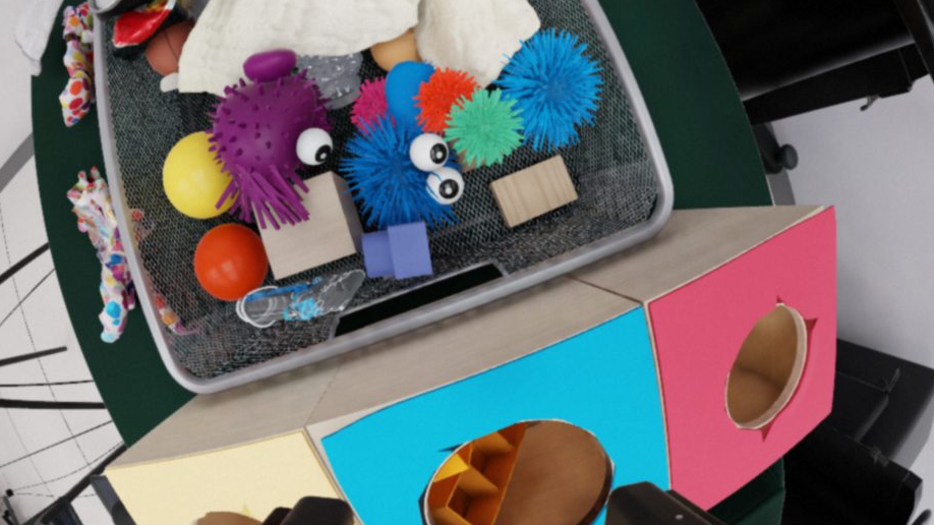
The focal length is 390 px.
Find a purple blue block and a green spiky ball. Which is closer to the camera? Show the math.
Purple blue block: at (410, 260), depth ≈ 21.1 cm
Green spiky ball: at (487, 133), depth ≈ 19.0 cm
Comparison: 19.0 < 21.1
Closer to the camera: green spiky ball
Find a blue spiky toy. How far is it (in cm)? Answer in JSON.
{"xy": [409, 185], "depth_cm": 21.3}
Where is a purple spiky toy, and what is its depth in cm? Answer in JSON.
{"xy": [259, 149], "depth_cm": 18.7}
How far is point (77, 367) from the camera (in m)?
1.02
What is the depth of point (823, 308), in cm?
12.8
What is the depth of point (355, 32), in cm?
20.3
